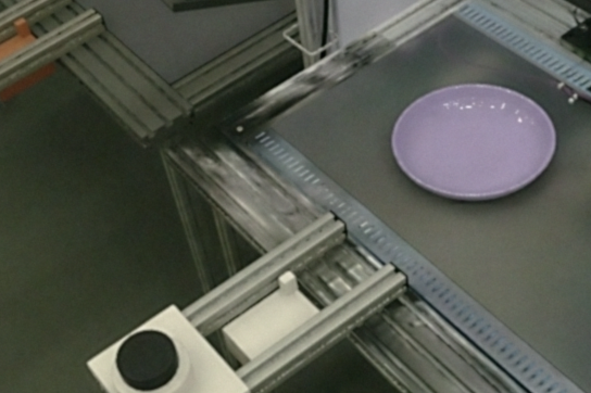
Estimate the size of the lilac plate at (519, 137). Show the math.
Real size ≈ 20.0 cm
Edge pixels: (392, 142), (555, 142)
Size in pixels = 555 − 392 = 163 px
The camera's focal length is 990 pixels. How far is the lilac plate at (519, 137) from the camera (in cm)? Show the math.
Distance from the camera = focal length × real size / size in pixels = 990 × 20.0 / 163 = 121.5 cm
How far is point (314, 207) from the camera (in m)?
1.253
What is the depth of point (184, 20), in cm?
155.5
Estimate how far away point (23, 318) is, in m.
2.219
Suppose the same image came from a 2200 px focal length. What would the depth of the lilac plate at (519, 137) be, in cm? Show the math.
Distance from the camera = focal length × real size / size in pixels = 2200 × 20.0 / 163 = 269.9 cm
